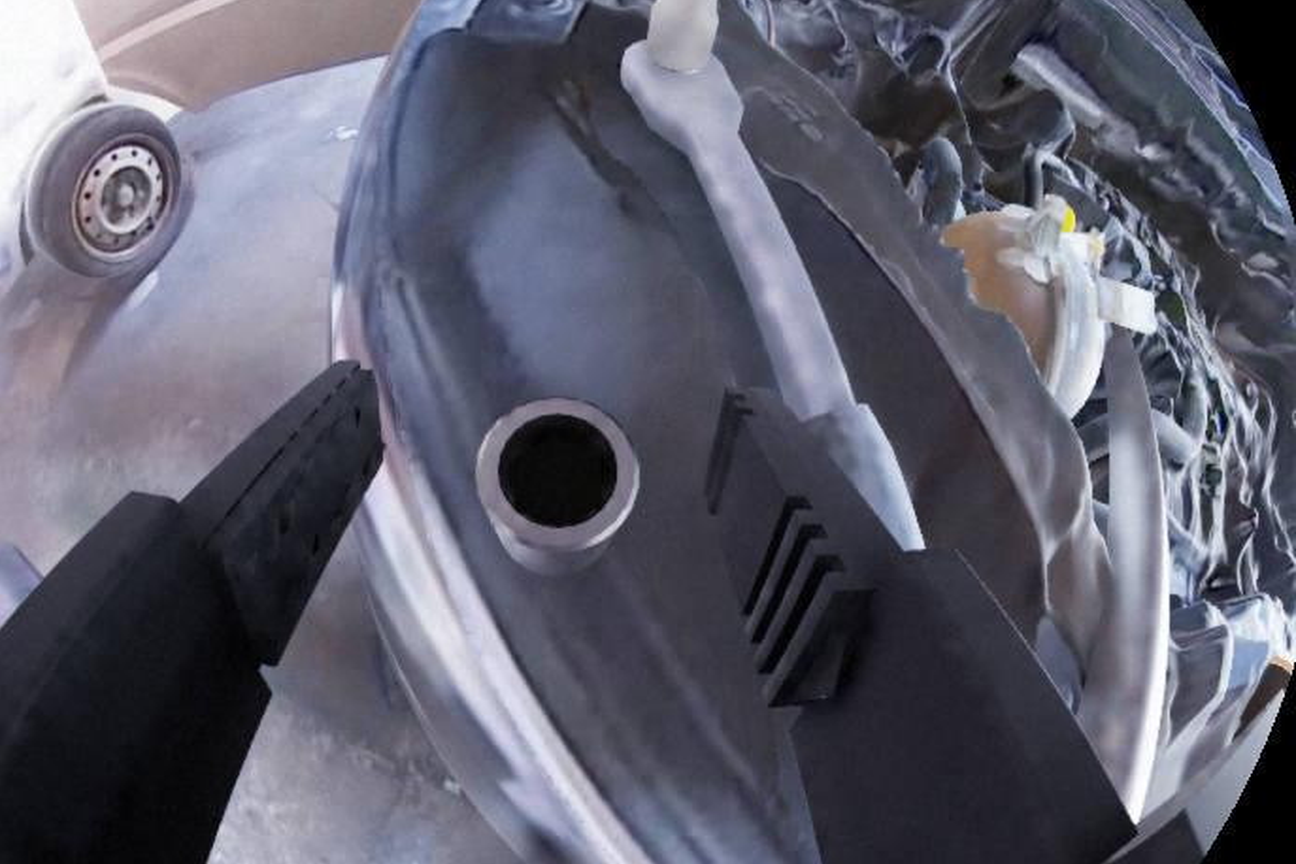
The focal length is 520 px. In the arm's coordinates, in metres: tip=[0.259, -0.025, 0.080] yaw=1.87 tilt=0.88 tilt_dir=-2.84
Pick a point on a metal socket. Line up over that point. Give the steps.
Metal socket: pixel (574, 485)
Where the gripper would land: (549, 473)
Error right in the picture ≈ 0.004 m
Error up in the picture ≈ -0.002 m
Picture right, in the arm's axes = (cos(yaw), sin(yaw)) = (cos(1.87), sin(1.87)) = (-0.295, 0.956)
Picture up, in the arm's axes = (-sin(yaw), cos(yaw)) = (-0.956, -0.295)
Move = error right × picture right + error up × picture up = 0.004 × (-0.295, 0.956) + (-0.002) × (-0.956, -0.295) = (0.001, 0.004) m
Goal = tip + move = (0.259, -0.025) + (0.001, 0.004) = (0.260, -0.021) m
Distance to move = √(0.001² + 0.004²) = 0.004 m
Already lined up (within 0.02 m)? 0.004 < 0.02, so yes
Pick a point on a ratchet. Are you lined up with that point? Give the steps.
Ratchet: pixel (806, 382)
Where the gripper would land: (549, 473)
Error right in the picture ≈ 0.055 m
Error up in the picture ≈ 0.027 m
Picture right, in the arm's axes = (cos(yaw), sin(yaw)) = (cos(1.87), sin(1.87)) = (-0.295, 0.956)
Picture up, in the arm's axes = (-sin(yaw), cos(yaw)) = (-0.956, -0.295)
Move = error right × picture right + error up × picture up = 0.055 × (-0.295, 0.956) + 0.027 × (-0.956, -0.295) = (-0.042, 0.045) m
Goal = tip + move = (0.259, -0.025) + (-0.042, 0.045) = (0.217, 0.020) m
Distance to move = √((-0.042)² + 0.045²) = 0.062 m
Lined up (within 0.02 m)? 0.062 ≥ 0.02, so no
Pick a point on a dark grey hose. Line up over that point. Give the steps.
Dark grey hose: pixel (940, 185)
Where the gripper would land: (549, 473)
Error right in the picture ≈ 0.224 m
Error up in the picture ≈ 0.218 m
Picture right, in the arm's axes = (cos(yaw), sin(yaw)) = (cos(1.87), sin(1.87)) = (-0.295, 0.956)
Picture up, in the arm's axes = (-sin(yaw), cos(yaw)) = (-0.956, -0.295)
Move = error right × picture right + error up × picture up = 0.224 × (-0.295, 0.956) + 0.218 × (-0.956, -0.295) = (-0.274, 0.150) m
Goal = tip + move = (0.259, -0.025) + (-0.274, 0.150) = (-0.015, 0.125) m
Distance to move = √((-0.274)² + 0.150²) = 0.312 m
Already lined up (within 0.02 m)? 0.312 ≥ 0.02, so no
